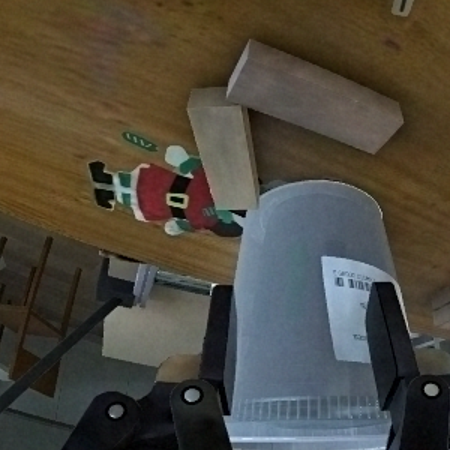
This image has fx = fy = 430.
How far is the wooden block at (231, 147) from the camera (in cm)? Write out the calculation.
Physical span ≈ 2.6 cm
Opposite edges: (199, 153), (253, 144)
Span in pixels = sqrt((253 - 199)^2 + (153 - 144)^2) = 55 px
Distance from the camera = focal length * physical span / span in pixels = 430 * 2.6 / 55 = 20.3 cm
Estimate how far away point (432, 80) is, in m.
0.181
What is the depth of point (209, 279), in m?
0.345
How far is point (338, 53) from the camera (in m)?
0.173
